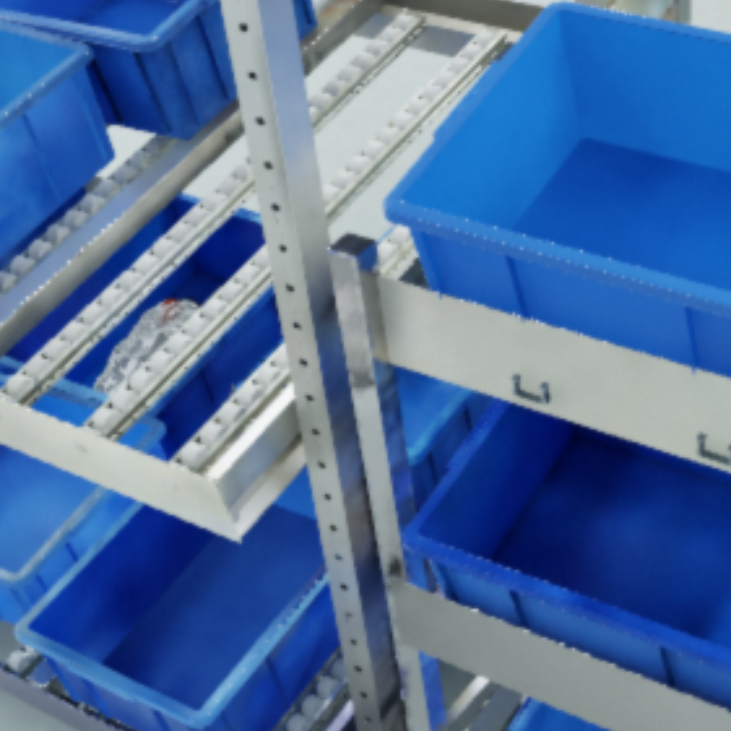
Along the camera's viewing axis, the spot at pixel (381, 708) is 2.18 meters out.
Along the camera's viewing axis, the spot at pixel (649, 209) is 1.77 meters out.
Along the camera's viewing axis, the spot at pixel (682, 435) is 1.57 meters out.
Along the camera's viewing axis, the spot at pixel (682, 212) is 1.75 meters out.
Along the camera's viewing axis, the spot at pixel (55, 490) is 2.72 meters out.
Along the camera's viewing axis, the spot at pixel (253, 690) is 2.20 meters out.
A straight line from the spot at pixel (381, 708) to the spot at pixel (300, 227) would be 0.75 meters long.
